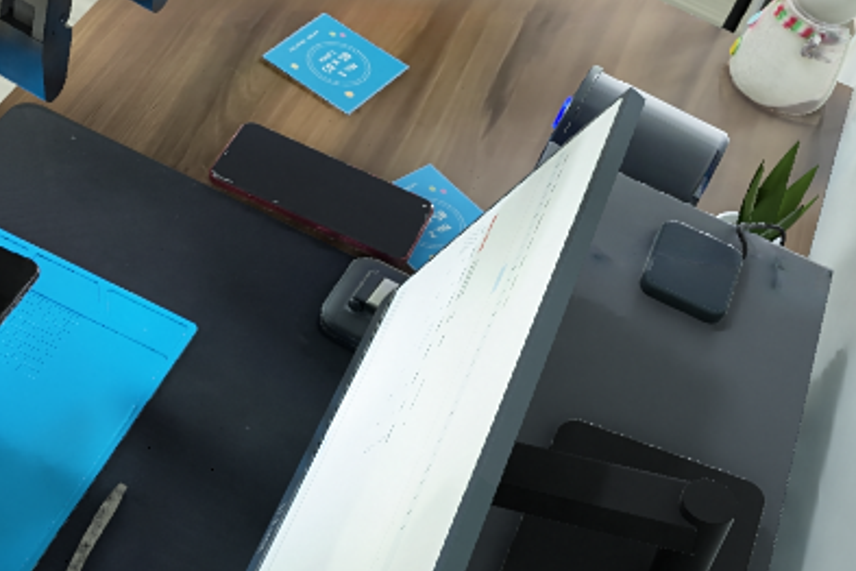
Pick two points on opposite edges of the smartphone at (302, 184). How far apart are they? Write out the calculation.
True size ~ 16.2 cm
Edges: (224, 149), (420, 237)
Size in the image = sqrt((420 - 224)**2 + (237 - 149)**2) = 215 px
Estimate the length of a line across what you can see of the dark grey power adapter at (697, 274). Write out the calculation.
True size ~ 5.5 cm
Edges: (649, 252), (733, 291)
Size in the image = sqrt((733 - 649)**2 + (291 - 252)**2) = 93 px
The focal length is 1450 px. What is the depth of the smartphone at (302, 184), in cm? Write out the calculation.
Depth = focal length * true size / size in the image = 1450 * 16.2 / 215 = 109.3 cm
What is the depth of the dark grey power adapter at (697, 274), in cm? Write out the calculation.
Depth = focal length * true size / size in the image = 1450 * 5.5 / 93 = 85.8 cm
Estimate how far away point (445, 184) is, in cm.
113.4
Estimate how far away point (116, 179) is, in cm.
105.1
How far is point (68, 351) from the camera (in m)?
0.945
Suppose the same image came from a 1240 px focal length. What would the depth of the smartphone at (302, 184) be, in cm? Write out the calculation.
Depth = focal length * true size / size in the image = 1240 * 16.2 / 215 = 93.4 cm
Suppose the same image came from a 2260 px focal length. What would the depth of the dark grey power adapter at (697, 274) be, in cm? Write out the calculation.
Depth = focal length * true size / size in the image = 2260 * 5.5 / 93 = 133.7 cm
